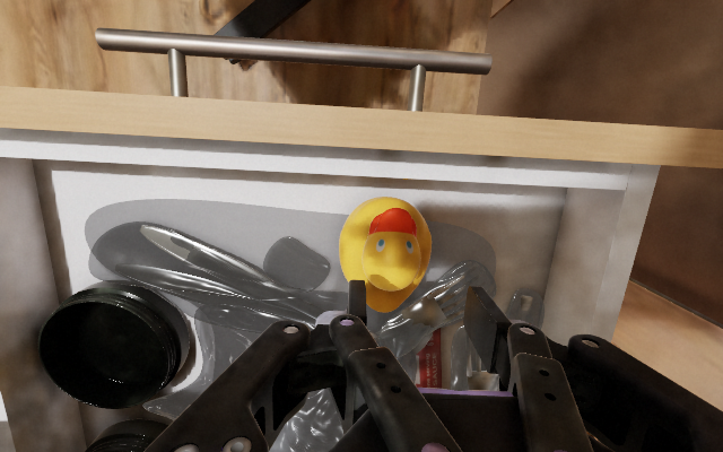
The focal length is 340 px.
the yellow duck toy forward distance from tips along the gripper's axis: 27 mm.
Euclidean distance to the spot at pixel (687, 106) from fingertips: 337 mm.
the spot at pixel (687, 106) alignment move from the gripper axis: Right: 271 mm; up: 105 mm.
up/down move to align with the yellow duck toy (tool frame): Up: 18 mm.
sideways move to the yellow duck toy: Left: 18 mm.
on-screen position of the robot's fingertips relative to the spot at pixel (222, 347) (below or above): Above.
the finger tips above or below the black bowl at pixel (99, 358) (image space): Above.
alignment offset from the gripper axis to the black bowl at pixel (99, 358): Left: 234 mm; down: 93 mm.
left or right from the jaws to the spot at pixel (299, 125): Left.
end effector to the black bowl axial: 83 mm.
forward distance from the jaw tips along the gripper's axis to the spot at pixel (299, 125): 6 mm.
